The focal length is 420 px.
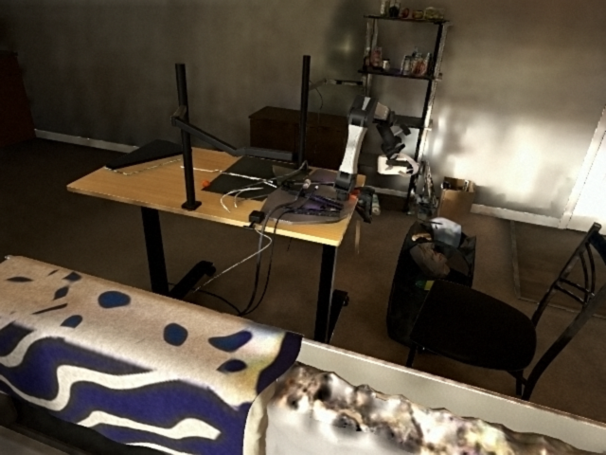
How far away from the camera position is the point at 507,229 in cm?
346.3

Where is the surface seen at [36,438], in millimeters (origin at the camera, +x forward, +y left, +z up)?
(1366, 861, -681)

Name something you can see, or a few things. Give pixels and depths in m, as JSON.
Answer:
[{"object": "cloth", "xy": [452, 234], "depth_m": 2.257}, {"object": "open carton", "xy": [457, 209], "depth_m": 3.436}, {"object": "black chair", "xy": [480, 325], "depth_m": 1.698}, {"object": "tall shelves", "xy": [396, 200], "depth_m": 3.734}]

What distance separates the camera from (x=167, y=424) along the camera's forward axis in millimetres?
1069

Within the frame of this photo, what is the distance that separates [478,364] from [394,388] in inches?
24.99

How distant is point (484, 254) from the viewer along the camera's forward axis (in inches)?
122.11

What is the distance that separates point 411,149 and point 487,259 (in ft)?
3.735

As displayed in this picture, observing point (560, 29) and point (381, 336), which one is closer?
point (381, 336)

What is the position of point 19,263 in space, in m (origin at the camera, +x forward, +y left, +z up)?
(1.325, 0.889, -0.114)

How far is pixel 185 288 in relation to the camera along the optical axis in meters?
2.409

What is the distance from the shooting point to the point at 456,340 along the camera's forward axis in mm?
1622

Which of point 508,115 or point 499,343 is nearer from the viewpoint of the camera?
point 499,343

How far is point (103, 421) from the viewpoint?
1.158 meters

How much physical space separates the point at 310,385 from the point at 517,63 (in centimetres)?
306.2

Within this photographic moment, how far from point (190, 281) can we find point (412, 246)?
1.278 m

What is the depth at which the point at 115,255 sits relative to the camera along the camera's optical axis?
2.829 m

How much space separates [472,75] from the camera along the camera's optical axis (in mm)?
3231

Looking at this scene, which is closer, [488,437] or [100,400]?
[488,437]
